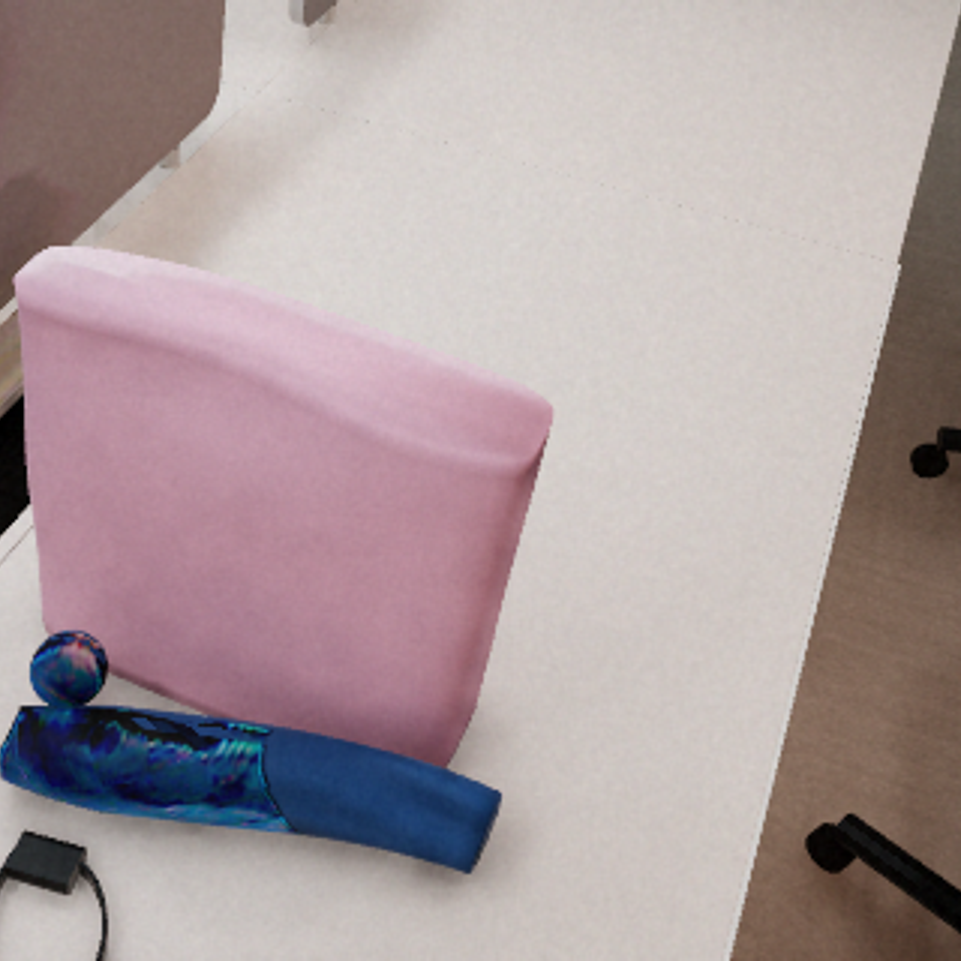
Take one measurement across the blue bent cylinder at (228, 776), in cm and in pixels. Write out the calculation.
Physical size ≈ 28.0 cm
Endpoints: (41, 705), (474, 870)
Size in pixels = √((474 - 41)² + (870 - 705)²) = 463 px
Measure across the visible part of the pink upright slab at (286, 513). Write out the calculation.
Physical size ≈ 31.0 cm
Endpoints: (27, 444), (510, 573)
Size in pixels = √((510 - 27)² + (573 - 444)²) = 500 px
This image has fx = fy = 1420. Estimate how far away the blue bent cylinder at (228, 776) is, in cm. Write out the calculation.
Depth = focal length · physical size / size in pixels = 1420 · 28.0 / 463 = 85.9 cm
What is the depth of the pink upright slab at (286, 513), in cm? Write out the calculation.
Depth = focal length · physical size / size in pixels = 1420 · 31.0 / 500 = 88.0 cm
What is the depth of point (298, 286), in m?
1.32
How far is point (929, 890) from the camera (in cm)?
163.0
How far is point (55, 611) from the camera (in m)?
0.96
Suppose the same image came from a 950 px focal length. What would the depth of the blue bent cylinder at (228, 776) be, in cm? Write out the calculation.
Depth = focal length · physical size / size in pixels = 950 · 28.0 / 463 = 57.5 cm
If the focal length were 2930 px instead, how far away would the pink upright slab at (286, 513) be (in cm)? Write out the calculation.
Depth = focal length · physical size / size in pixels = 2930 · 31.0 / 500 = 181.7 cm
